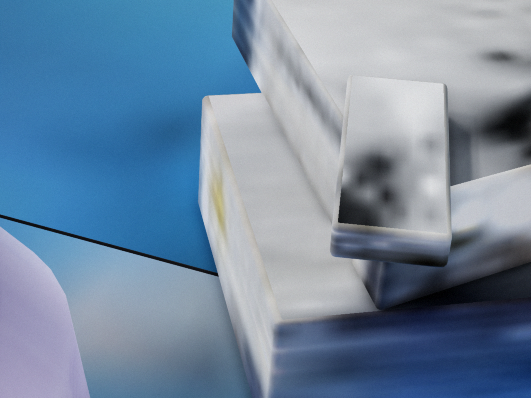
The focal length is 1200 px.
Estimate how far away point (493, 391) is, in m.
0.407
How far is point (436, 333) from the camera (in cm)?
38.5
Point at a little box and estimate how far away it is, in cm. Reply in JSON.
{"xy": [403, 219], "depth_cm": 32.8}
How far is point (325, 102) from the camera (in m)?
0.404
